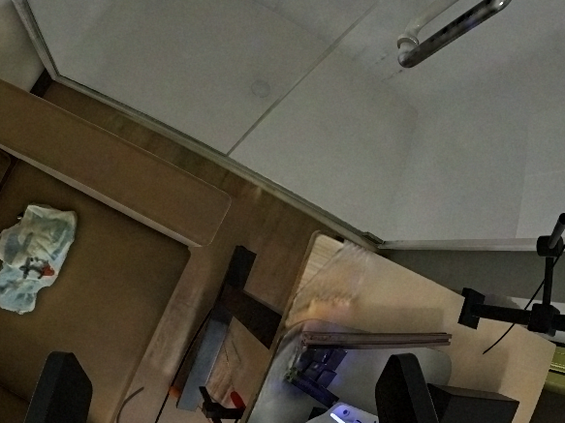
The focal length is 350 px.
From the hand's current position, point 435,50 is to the right.
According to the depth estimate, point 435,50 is 0.35 m from the camera.
